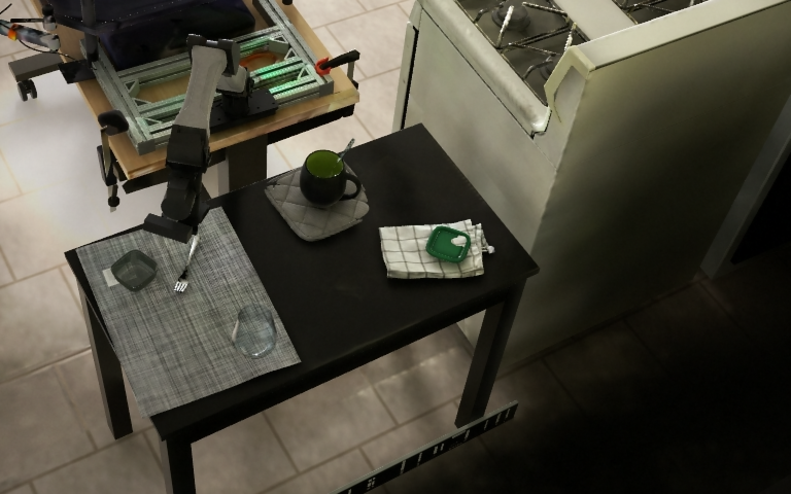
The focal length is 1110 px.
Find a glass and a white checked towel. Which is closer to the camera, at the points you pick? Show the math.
Glass: pixel (250, 331), depth ≈ 215.5 cm
White checked towel: pixel (411, 247), depth ≈ 244.8 cm
Comparison: 215.5 < 244.8
Closer to the camera: glass
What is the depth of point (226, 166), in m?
2.740
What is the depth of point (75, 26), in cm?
260.9
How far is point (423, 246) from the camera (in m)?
2.450
